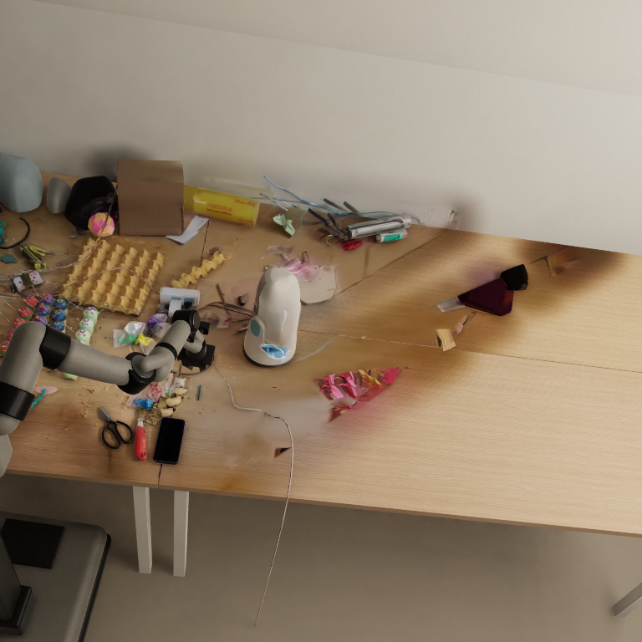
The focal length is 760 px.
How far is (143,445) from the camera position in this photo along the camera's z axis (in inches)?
86.94

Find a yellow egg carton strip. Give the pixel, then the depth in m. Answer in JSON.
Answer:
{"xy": [182, 284], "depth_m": 2.636}

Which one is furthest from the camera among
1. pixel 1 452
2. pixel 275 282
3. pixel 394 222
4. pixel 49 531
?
pixel 394 222

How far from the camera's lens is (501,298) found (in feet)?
9.31

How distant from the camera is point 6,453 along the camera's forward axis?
6.206 feet

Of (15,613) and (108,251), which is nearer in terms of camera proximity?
(15,613)

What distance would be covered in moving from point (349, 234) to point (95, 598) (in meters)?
1.58

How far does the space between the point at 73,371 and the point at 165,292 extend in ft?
2.83

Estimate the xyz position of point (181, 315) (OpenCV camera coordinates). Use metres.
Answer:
(-0.379, -0.015, 2.064)

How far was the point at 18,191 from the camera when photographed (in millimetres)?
2701

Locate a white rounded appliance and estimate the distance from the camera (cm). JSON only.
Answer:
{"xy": [277, 299], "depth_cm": 228.0}

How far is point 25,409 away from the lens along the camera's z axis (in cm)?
164.6

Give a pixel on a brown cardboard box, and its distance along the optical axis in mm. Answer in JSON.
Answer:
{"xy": [144, 191], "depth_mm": 2633}

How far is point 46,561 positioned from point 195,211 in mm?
1333

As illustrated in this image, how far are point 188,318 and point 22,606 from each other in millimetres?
1078

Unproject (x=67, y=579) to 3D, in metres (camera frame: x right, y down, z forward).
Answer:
(-0.831, 0.847, 2.480)

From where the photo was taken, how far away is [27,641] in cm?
234.2

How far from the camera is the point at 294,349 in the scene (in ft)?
8.23

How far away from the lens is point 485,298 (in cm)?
282.7

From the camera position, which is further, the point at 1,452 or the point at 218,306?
the point at 218,306
